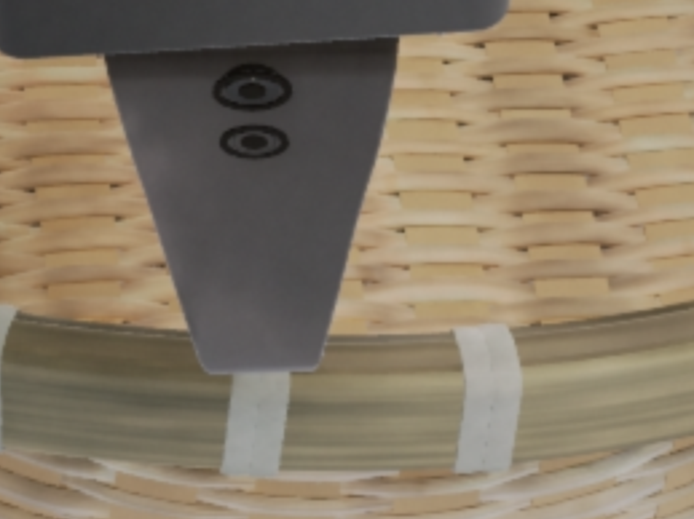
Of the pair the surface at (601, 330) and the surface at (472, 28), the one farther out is the surface at (601, 330).
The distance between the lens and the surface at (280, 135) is 0.568 m.
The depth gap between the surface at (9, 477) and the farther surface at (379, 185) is 0.126 m.
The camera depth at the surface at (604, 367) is 0.670 m.
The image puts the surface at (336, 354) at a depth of 0.668 m.
